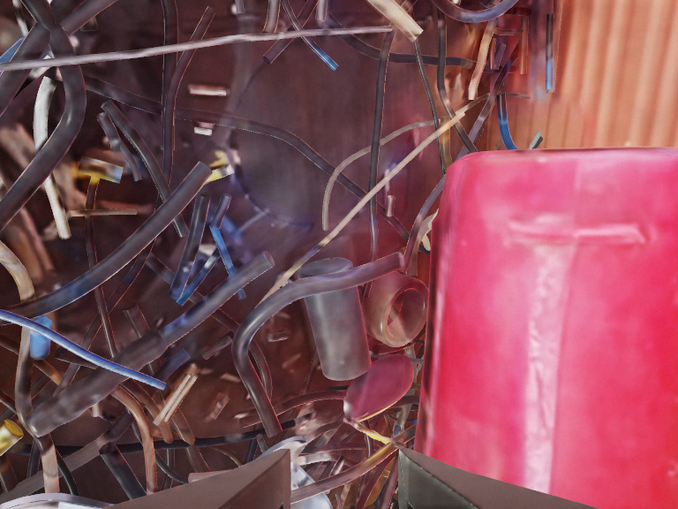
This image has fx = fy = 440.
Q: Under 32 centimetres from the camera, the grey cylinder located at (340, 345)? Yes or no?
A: Yes.
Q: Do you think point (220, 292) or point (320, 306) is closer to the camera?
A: Point (220, 292).
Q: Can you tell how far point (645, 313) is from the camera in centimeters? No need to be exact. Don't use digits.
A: Twelve centimetres.
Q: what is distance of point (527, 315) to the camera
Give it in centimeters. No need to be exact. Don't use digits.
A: Thirteen centimetres.
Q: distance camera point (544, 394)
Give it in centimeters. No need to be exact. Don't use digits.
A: Thirteen centimetres.
